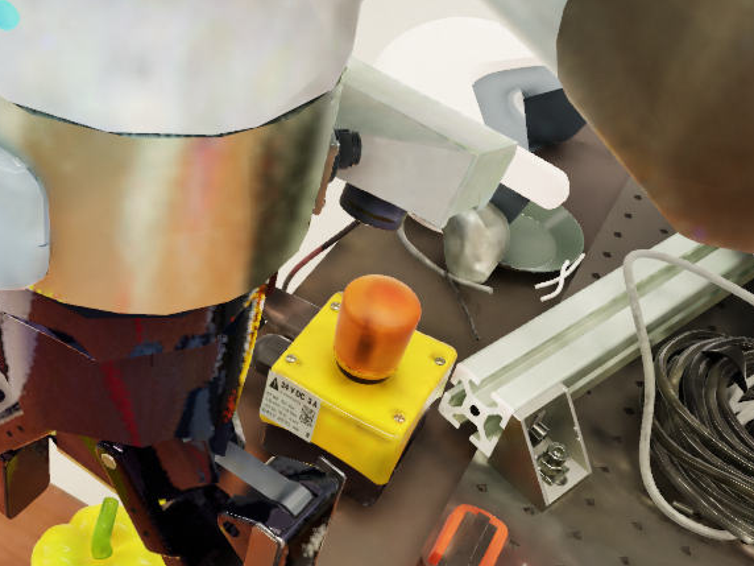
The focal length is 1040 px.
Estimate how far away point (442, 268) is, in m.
0.660
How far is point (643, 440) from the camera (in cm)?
53.8
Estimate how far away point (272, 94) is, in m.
0.189
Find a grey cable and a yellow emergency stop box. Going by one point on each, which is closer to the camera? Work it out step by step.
Grey cable: at (649, 253), depth ≈ 57.0 cm
Yellow emergency stop box: at (360, 403), depth ≈ 49.5 cm
Comparison: 49.5 < 57.0
Answer: yellow emergency stop box
